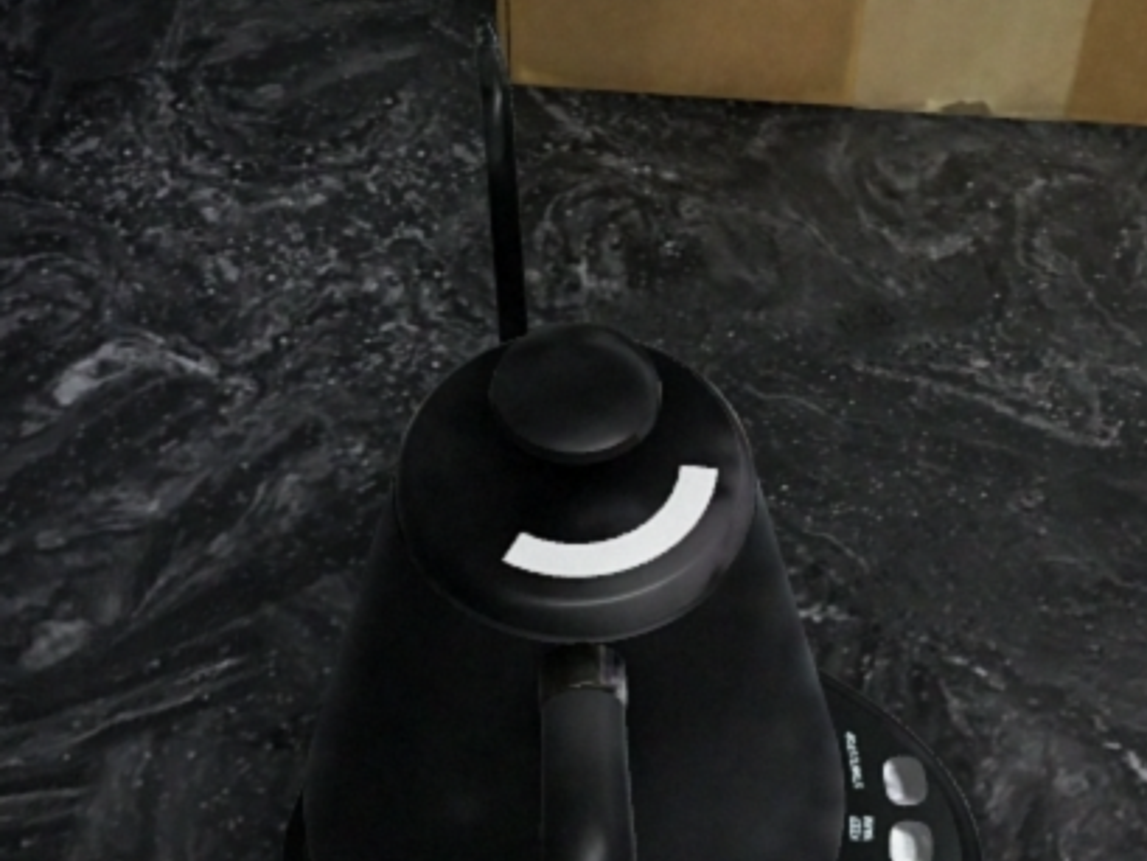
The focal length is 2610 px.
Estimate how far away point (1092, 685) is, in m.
0.778
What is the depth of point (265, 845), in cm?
73.6
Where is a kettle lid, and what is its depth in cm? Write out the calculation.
Pixel: (652, 483)
Endpoints: (396, 479), (754, 479)
Apparent size = 754 − 396 = 358 px
Real size ≈ 7.8 cm
Depth = focal length × real size ÷ apparent size = 2610 × 7.8 ÷ 358 = 56.9 cm
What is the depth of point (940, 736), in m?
0.766
